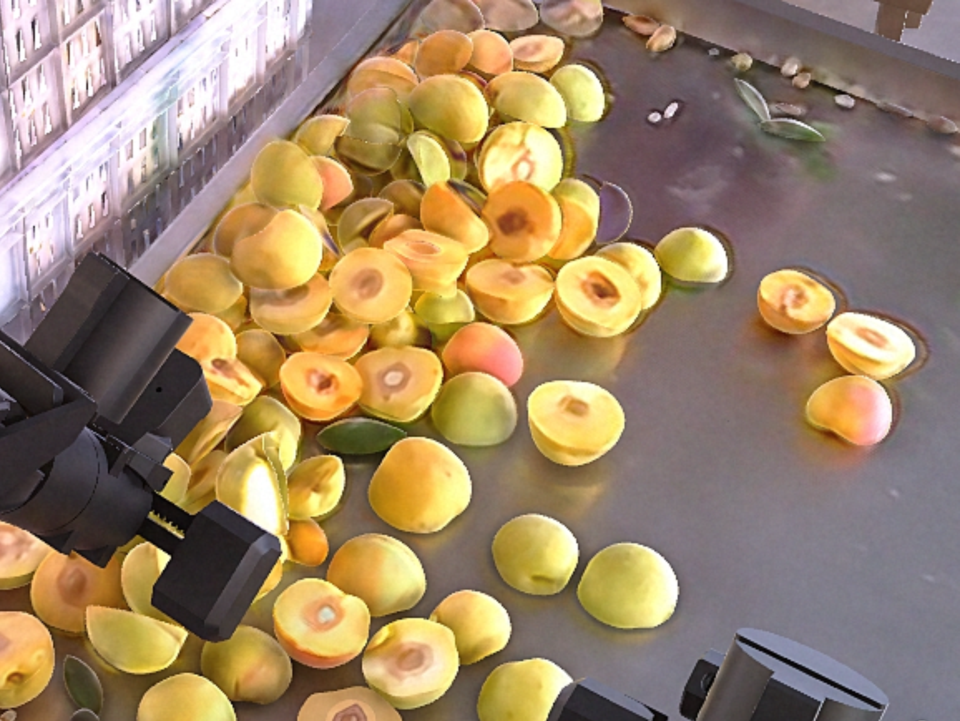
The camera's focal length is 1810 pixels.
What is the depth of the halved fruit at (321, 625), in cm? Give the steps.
Actual span ≈ 6.5 cm
Edges: (275, 603), (363, 646)
Apparent span = sqrt((363 - 275)^2 + (646 - 603)^2) = 98 px
Distance from the camera = focal length * actual span / apparent span = 1810 * 6.5 / 98 = 120.1 cm
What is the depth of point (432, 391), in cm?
133.4
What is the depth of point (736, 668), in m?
0.633
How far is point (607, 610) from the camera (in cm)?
122.5
